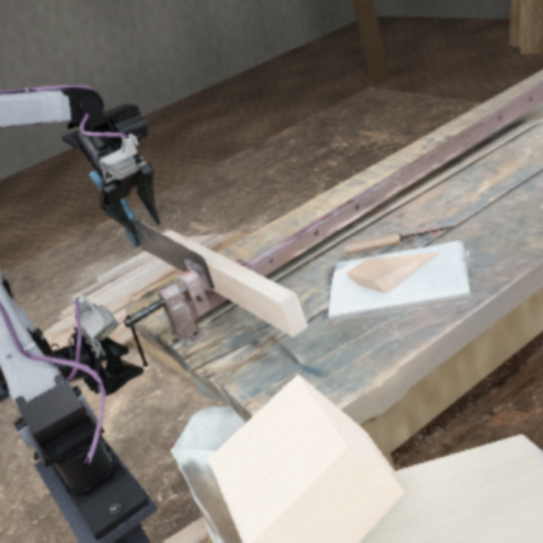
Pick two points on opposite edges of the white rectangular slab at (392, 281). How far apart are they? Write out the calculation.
Physical size ≈ 23.4 cm
Edges: (330, 293), (465, 268)
Apparent size = sqrt((465 - 330)^2 + (293 - 268)^2) = 137 px
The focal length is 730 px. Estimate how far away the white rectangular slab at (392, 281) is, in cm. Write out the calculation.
Distance = focal length * physical size / apparent size = 730 * 23.4 / 137 = 124.7 cm
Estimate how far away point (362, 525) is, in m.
0.47
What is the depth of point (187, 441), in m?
1.22
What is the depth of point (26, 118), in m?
1.24
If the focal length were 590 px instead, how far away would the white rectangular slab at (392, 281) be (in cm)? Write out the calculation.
Distance = focal length * physical size / apparent size = 590 * 23.4 / 137 = 100.8 cm
